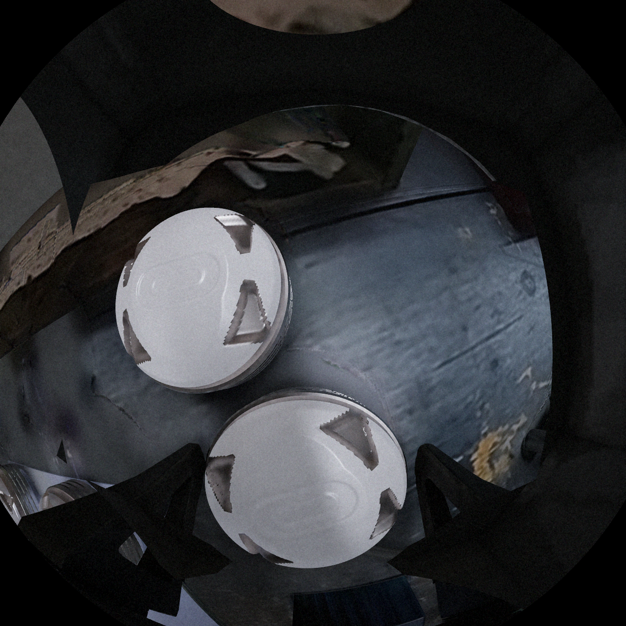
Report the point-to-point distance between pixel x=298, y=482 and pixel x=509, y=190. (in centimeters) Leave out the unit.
24.1
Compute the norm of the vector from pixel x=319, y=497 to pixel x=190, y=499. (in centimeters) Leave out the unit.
5.2
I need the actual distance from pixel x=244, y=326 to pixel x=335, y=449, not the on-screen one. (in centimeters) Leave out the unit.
5.2
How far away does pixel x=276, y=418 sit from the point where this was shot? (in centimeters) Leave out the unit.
7.7
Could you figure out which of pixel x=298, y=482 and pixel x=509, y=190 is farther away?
pixel x=509, y=190
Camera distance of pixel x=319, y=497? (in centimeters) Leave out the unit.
6.6
